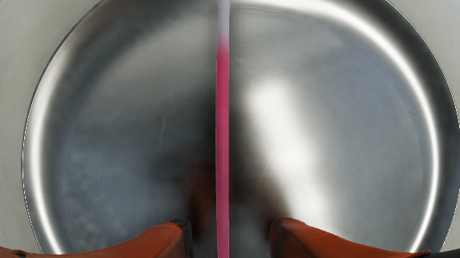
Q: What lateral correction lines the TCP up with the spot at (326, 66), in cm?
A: right by 4 centimeters
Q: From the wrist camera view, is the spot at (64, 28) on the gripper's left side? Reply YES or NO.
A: YES
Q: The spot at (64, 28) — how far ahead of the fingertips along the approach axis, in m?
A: about 0.01 meters
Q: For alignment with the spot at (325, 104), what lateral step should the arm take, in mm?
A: right by 38 millimeters
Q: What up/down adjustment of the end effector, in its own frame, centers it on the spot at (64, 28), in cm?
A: up by 10 centimeters
